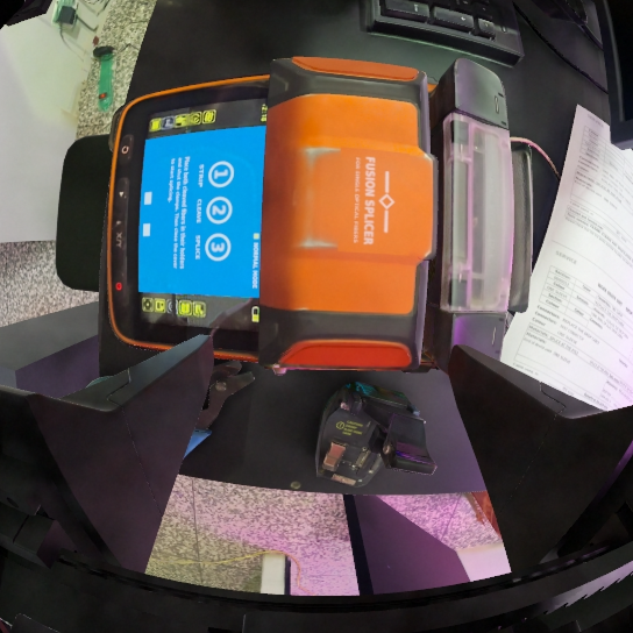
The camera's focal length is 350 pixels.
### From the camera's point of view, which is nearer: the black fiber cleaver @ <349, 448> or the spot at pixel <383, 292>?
the spot at pixel <383, 292>

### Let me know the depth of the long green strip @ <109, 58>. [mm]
about 805 millimeters

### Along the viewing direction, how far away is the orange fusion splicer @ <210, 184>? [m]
about 0.149 meters

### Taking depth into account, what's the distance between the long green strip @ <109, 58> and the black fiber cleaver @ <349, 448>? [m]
about 1.310 meters

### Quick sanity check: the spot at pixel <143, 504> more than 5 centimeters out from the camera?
yes

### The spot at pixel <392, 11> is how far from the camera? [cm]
about 18.8 centimeters

